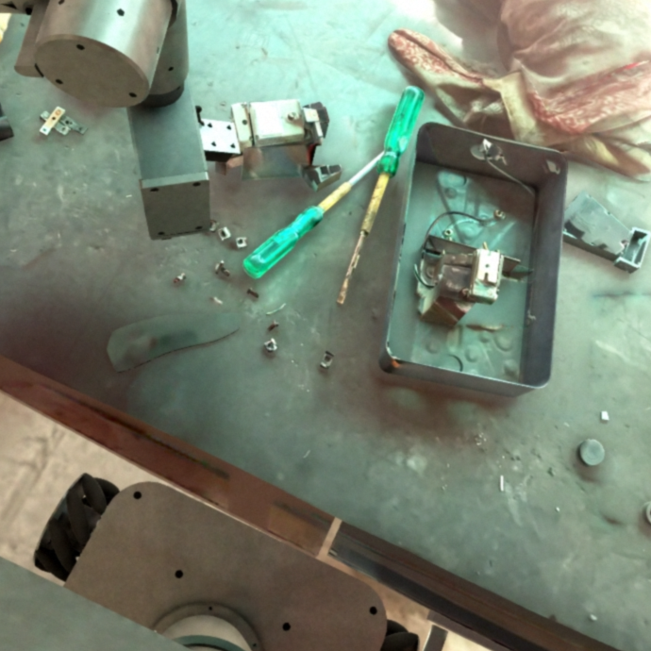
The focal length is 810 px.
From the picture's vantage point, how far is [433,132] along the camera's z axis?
0.72 meters

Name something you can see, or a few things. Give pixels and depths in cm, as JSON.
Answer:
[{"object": "green screwdriver", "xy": [401, 129], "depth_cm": 75.0}, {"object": "round cap", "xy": [589, 458], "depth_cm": 68.7}]

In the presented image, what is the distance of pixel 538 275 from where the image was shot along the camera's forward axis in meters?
0.72

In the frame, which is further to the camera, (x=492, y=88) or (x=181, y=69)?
(x=492, y=88)

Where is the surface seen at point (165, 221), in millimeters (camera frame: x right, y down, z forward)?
(-111, -72, 560)

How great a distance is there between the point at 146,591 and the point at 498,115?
2.950 feet

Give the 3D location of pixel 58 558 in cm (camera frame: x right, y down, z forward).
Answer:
(-45.8, 39.8, 139.2)

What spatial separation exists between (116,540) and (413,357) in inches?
30.09

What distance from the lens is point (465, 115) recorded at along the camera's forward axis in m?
0.78

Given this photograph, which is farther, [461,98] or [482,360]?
[461,98]

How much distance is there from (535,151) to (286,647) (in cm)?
88.2

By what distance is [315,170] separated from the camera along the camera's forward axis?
719mm

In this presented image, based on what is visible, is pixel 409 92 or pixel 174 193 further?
pixel 409 92

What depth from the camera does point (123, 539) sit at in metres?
1.27

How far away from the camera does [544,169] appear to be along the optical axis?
0.75 metres

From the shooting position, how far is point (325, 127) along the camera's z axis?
0.74m

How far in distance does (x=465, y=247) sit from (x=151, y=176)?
0.31 m

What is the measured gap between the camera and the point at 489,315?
2.376ft
